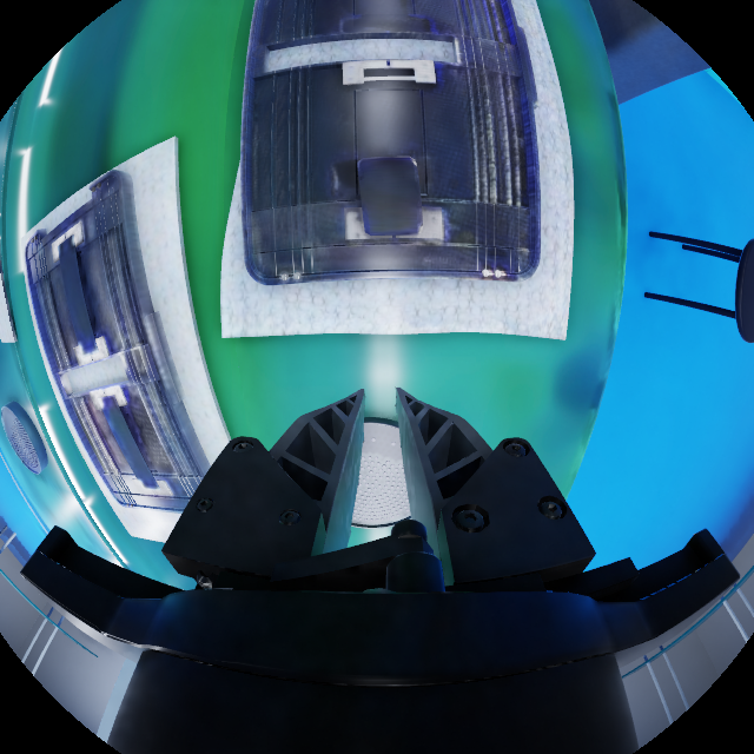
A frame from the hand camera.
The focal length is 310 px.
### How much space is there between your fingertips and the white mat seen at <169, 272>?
0.158 m

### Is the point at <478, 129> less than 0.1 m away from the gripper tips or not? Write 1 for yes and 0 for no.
0

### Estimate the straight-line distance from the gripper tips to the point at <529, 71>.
0.209 m

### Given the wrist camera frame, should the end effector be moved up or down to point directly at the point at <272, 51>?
Up

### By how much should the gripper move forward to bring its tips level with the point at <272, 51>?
0.062 m

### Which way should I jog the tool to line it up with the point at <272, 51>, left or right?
Left

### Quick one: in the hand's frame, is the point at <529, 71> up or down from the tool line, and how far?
Up: 0.183 m

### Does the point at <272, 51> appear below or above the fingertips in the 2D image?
Above

